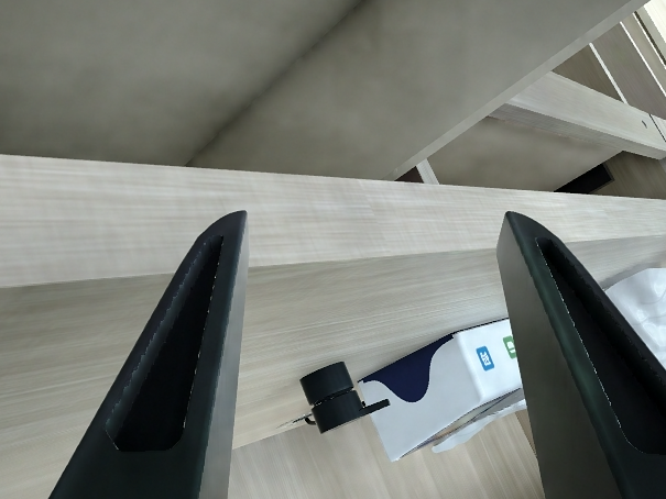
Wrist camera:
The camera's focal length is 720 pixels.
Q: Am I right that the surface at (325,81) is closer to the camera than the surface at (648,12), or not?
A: yes
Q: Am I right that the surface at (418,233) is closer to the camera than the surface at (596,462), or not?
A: no
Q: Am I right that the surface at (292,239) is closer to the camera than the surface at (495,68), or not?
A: yes
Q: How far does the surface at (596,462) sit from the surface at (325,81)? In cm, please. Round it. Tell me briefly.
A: Roughly 30 cm.
